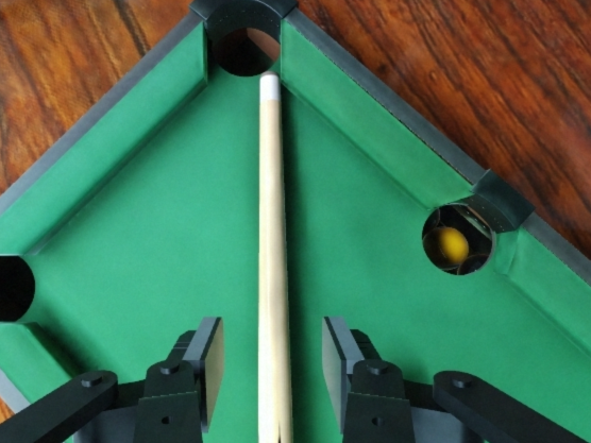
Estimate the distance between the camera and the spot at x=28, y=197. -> 0.183 m
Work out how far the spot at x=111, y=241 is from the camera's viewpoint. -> 0.200 m
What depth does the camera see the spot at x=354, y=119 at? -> 0.200 m
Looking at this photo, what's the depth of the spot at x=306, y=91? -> 0.202 m
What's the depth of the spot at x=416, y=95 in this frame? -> 0.282 m
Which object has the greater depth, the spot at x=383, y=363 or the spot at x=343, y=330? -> The spot at x=343, y=330
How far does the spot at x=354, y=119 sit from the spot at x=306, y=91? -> 0.027 m
